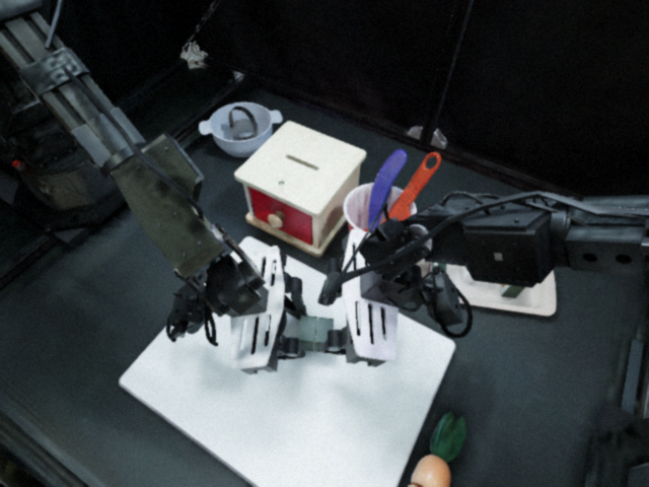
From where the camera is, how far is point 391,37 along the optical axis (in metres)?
0.66

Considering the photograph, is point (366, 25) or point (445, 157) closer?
point (366, 25)

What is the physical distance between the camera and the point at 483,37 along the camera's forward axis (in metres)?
0.58

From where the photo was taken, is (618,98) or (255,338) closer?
(255,338)

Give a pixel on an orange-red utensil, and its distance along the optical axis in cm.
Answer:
(411, 191), 53.6 cm

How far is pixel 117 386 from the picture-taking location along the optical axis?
0.51 meters

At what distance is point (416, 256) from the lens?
1.037 ft

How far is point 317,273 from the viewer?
60.0 cm

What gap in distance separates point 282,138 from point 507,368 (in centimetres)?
46.9

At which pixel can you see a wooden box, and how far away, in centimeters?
(308, 179), 57.1 centimeters

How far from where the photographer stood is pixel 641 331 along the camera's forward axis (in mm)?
559

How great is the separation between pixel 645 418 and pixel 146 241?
0.73 meters

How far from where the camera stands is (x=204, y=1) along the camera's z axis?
0.81 m

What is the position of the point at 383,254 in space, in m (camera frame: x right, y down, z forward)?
(0.052, 0.009, 0.343)

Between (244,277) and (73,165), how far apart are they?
0.40m

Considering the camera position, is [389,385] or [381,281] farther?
[389,385]

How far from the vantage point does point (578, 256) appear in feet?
0.77

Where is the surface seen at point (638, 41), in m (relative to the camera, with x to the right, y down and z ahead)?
(0.396, -0.255, 0.494)

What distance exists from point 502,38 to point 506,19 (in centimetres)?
2.5

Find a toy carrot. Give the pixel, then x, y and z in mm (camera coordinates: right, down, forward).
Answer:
(448, 431), at (145, 219, 455)
